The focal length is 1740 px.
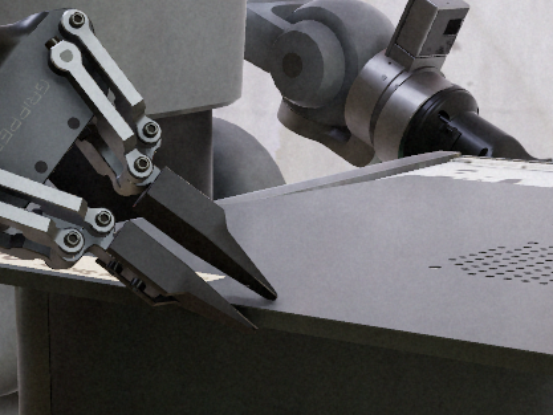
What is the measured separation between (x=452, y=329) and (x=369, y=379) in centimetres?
11.5

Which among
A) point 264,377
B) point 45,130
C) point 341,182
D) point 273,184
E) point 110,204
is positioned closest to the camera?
point 45,130

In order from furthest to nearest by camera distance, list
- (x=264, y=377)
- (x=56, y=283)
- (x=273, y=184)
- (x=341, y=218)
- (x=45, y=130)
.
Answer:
(x=273, y=184) > (x=341, y=218) > (x=264, y=377) > (x=56, y=283) > (x=45, y=130)

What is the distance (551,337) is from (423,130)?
65.7 centimetres

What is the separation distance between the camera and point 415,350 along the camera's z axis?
568 millimetres

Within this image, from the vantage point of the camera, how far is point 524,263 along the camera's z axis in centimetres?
69.9

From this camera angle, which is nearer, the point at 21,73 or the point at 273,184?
the point at 21,73

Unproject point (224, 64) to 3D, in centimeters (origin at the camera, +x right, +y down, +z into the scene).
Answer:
(-3.2, -8.9, 107.7)

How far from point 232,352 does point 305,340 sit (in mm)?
38

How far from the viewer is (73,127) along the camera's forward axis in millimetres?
596

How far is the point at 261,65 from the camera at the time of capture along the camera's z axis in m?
1.29

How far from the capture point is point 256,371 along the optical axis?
71.3 centimetres

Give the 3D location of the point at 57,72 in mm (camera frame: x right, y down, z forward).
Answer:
(-75, -46, 596)

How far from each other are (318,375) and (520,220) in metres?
0.17

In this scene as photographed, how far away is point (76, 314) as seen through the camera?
2.520 feet

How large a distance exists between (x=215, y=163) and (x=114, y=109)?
1.830ft

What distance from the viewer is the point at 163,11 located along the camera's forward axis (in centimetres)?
101.7

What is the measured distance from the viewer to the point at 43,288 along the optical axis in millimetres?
671

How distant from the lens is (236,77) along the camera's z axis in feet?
3.59

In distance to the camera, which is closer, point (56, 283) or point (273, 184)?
point (56, 283)

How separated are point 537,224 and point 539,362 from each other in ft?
0.88

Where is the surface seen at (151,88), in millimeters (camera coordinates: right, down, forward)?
(-73, -70, 1020)
